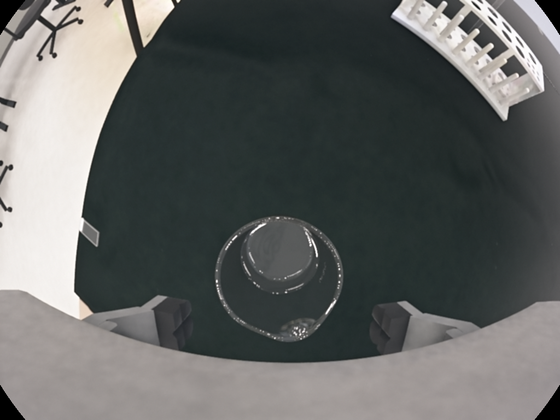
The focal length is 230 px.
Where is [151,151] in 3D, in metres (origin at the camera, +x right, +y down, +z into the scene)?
(-0.138, -0.063, 0.213)

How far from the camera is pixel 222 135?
0.695 feet

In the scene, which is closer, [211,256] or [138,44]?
[211,256]

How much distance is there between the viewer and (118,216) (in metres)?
0.214

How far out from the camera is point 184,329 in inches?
3.12

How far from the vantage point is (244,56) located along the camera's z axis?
0.690 ft

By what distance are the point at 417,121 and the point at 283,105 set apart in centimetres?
15.1

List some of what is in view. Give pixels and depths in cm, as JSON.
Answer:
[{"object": "clear glass beaker", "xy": [267, 297], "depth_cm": 16.3}, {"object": "white test tube rack", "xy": [501, 85], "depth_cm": 17.0}]

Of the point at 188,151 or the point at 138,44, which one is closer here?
the point at 188,151

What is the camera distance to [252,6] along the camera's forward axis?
0.209 m

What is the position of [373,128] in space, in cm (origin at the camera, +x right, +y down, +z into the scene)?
(9.6, -8.3, 21.0)

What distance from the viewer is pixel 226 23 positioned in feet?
0.689

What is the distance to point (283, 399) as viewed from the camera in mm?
26

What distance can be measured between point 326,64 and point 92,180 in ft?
1.012

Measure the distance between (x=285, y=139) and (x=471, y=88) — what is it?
284 millimetres

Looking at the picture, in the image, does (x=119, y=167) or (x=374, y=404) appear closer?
(x=374, y=404)

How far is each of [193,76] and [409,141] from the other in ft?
0.815

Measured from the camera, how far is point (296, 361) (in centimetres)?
21.4
